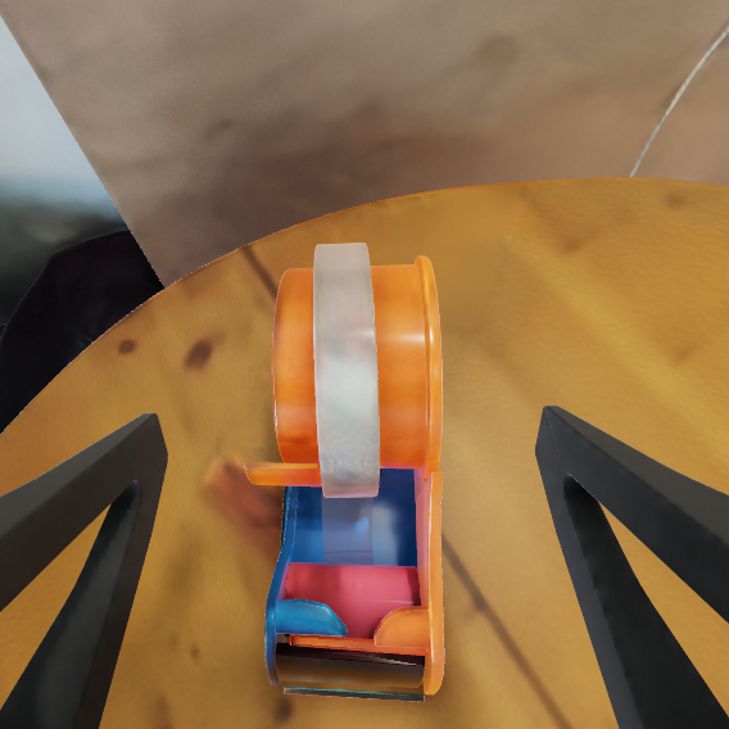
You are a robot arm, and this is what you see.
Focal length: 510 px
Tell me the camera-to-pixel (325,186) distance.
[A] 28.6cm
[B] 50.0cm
B
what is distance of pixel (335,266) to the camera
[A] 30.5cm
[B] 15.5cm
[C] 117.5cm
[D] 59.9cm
B
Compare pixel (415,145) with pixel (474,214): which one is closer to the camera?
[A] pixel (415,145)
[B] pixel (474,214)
B
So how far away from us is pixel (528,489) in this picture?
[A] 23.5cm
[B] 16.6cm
A
